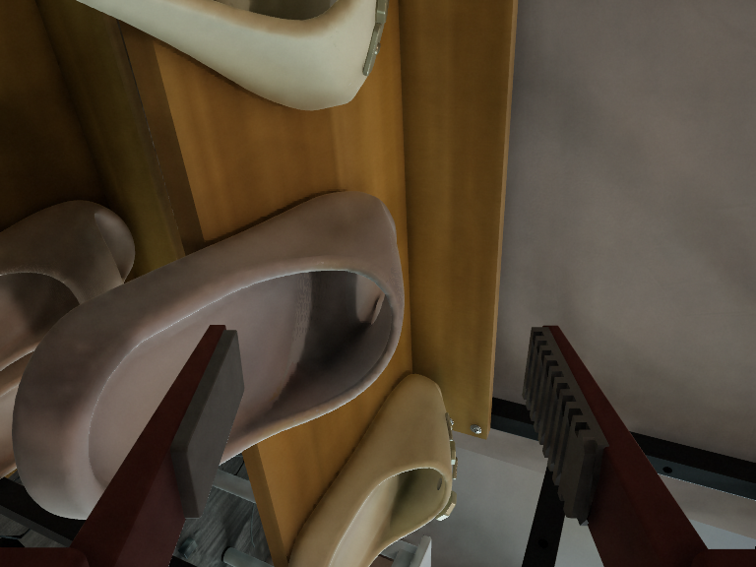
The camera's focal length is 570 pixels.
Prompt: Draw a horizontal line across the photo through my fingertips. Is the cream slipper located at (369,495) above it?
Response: no

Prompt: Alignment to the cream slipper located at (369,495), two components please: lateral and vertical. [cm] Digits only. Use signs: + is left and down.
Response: (0.8, 27.0)

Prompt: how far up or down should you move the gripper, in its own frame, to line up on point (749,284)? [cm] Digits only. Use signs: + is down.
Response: 12.4

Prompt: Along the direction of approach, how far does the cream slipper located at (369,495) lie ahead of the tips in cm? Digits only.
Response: 20.9

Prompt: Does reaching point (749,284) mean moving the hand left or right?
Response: right

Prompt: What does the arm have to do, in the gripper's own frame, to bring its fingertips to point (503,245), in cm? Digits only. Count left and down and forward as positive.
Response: (-11.5, 12.5, 37.0)

